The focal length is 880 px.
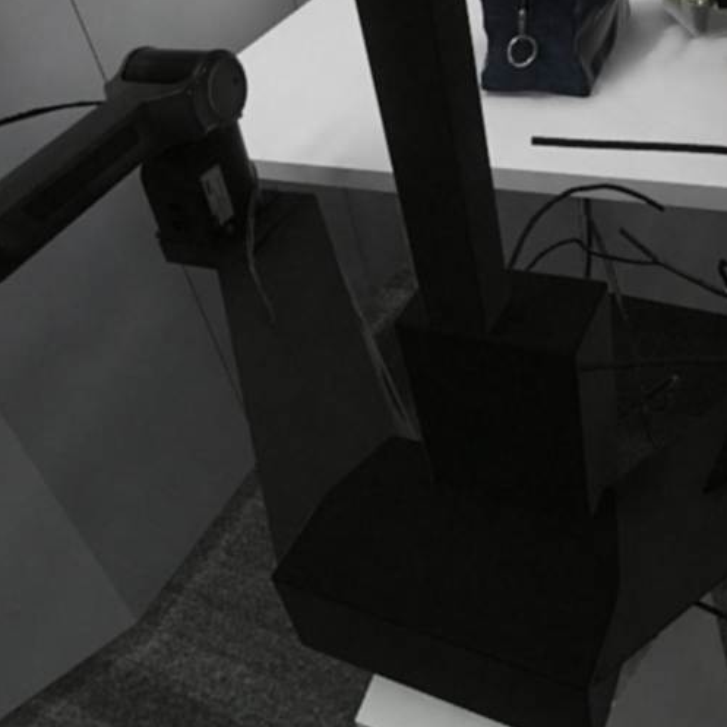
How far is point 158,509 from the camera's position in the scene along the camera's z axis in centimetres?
133.7

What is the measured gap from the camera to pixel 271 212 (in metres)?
0.790

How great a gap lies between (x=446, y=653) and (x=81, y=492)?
76.5 cm

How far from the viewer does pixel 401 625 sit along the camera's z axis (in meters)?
0.565

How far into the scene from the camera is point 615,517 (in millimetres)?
586

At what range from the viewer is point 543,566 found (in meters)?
0.571

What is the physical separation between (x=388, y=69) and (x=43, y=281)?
30.25 inches

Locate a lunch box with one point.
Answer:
[710,24]

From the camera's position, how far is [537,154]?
2.737 feet

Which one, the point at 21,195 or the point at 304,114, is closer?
the point at 21,195

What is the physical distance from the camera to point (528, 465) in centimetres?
57.6

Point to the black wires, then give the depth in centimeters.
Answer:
(537, 141), 45.1 centimeters

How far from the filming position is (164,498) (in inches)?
52.90

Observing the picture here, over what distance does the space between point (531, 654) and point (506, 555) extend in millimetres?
71

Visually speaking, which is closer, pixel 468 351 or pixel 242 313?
pixel 468 351

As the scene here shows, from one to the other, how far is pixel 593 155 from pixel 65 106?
1.581 feet

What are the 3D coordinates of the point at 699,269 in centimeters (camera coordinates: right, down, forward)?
(59.2, -16.5, 151.6)

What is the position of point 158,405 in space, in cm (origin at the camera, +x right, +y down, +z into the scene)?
(-29.7, 6.0, 129.3)

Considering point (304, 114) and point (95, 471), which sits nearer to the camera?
point (304, 114)
